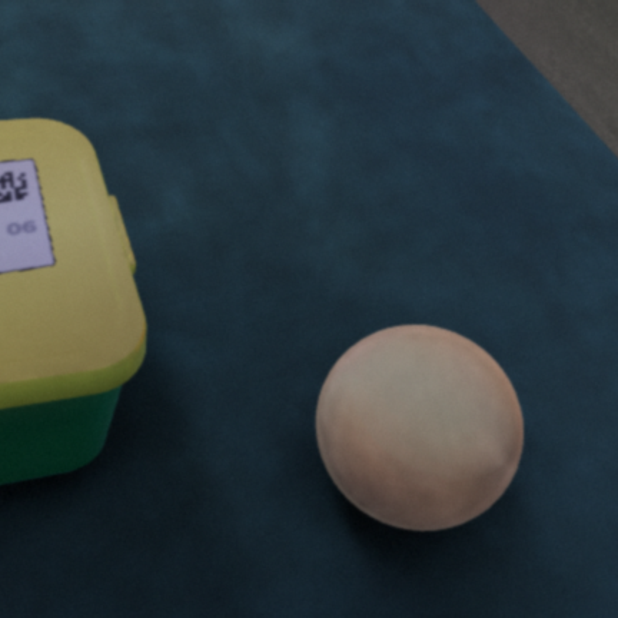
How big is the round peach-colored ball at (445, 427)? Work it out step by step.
Actual size: about 6.0 cm
Edges: (316, 427), (523, 427)
Size in the image = 523 - 316 = 207 px
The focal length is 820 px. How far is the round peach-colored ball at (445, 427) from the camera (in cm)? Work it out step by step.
Depth = focal length * actual size / size in the image = 820 * 6.0 / 207 = 23.8 cm
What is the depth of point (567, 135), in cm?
41.7
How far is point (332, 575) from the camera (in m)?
0.249
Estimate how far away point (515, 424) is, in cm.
23.7
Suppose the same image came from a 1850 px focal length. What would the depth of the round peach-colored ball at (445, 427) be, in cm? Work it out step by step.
Depth = focal length * actual size / size in the image = 1850 * 6.0 / 207 = 53.6 cm
